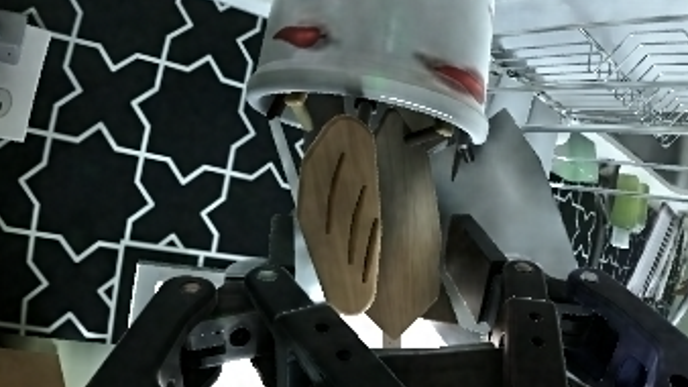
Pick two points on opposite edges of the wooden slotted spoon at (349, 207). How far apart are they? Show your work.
Real span ~ 3.4 cm
Endpoints: (297, 207), (380, 207)
Span in pixels = 380 - 297 = 83 px
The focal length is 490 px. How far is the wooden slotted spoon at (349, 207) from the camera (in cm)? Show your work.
Distance from the camera = focal length * real span / span in pixels = 490 * 3.4 / 83 = 20.1 cm
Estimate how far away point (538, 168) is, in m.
0.233
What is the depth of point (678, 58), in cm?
37.0
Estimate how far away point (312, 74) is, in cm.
22.2
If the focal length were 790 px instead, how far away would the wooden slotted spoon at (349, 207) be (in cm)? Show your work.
Distance from the camera = focal length * real span / span in pixels = 790 * 3.4 / 83 = 32.4 cm
